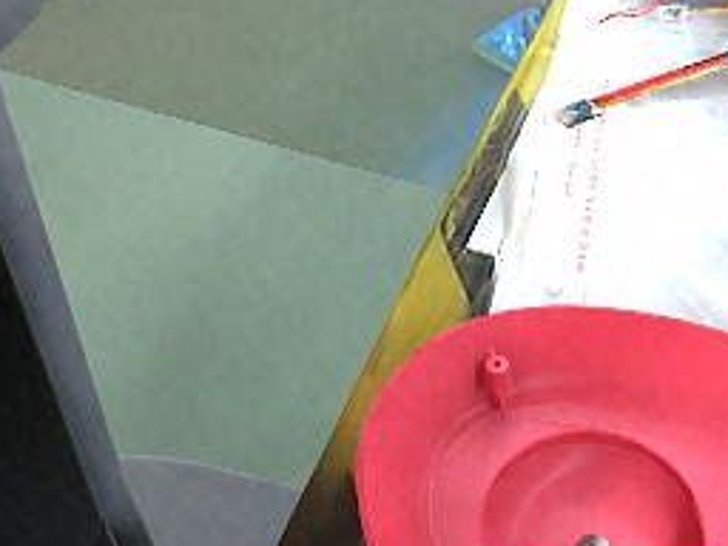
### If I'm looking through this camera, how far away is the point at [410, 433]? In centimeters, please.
It's roughly 25.6 centimeters from the lens.

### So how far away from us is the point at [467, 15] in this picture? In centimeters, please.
Close to 167.9 centimeters.

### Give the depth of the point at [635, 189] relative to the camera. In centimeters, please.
I'd say 34.0 centimeters.

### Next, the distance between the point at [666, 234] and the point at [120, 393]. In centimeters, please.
Approximately 99.9 centimeters.

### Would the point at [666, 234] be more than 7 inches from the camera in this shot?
yes

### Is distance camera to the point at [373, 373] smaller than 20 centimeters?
no

